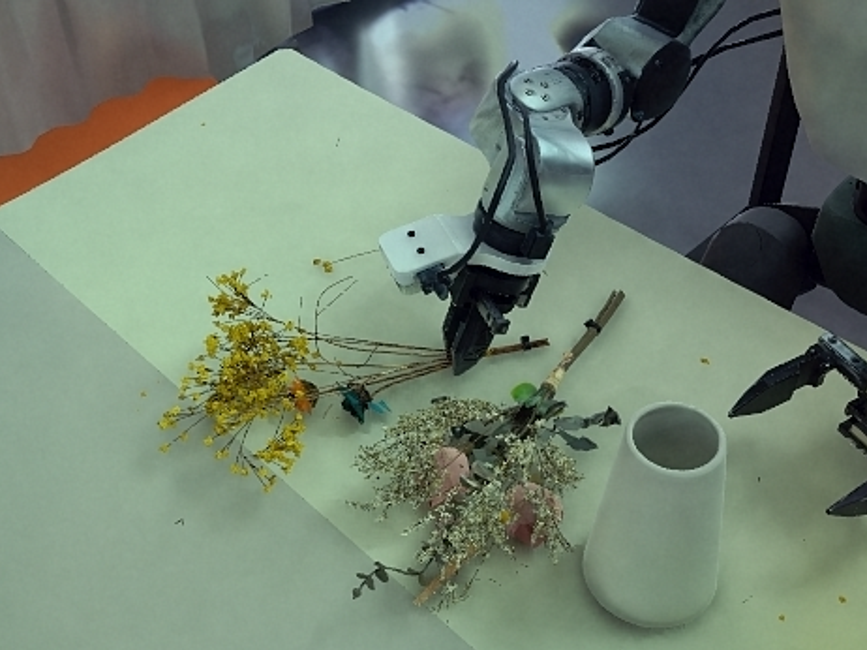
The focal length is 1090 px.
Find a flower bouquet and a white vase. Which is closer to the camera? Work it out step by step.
Flower bouquet: at (359, 395), depth ≈ 80.7 cm
White vase: at (667, 513), depth ≈ 61.0 cm
Depths: 61.0 < 80.7
Closer: white vase
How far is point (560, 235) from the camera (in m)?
0.947
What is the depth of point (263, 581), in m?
0.735
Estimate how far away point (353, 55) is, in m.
2.668
